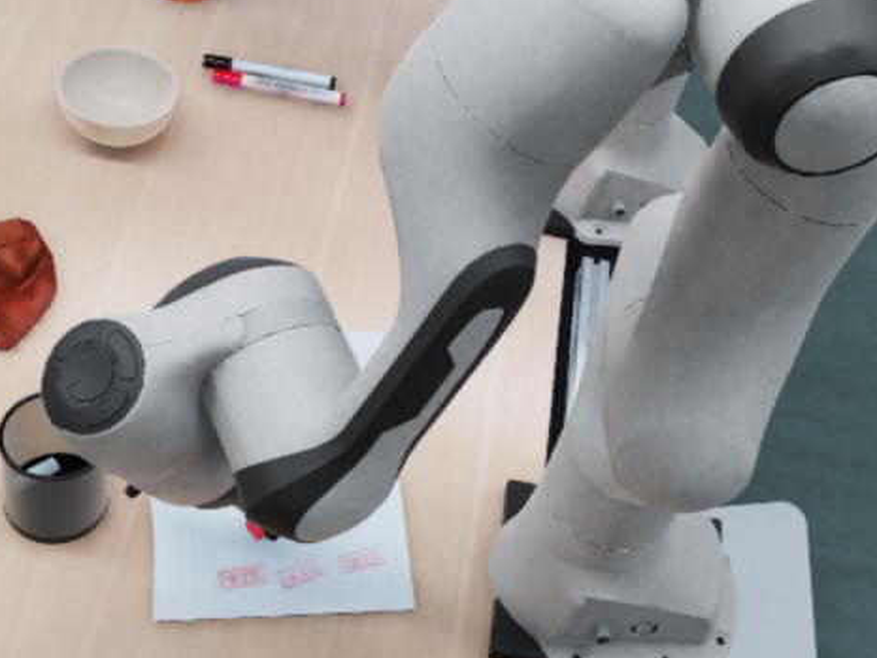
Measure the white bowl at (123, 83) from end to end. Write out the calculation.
Real size ≈ 12.0 cm
Edges: (58, 97), (177, 97)
Size in the image = 177 - 58 = 119 px
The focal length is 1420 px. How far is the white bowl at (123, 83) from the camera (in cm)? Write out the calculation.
Distance = focal length · real size / size in the image = 1420 · 12.0 / 119 = 143.2 cm
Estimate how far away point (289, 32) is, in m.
1.644
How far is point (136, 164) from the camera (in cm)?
145.3
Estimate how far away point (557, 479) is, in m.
1.099
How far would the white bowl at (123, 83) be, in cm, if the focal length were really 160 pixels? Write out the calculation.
Distance = focal length · real size / size in the image = 160 · 12.0 / 119 = 16.1 cm
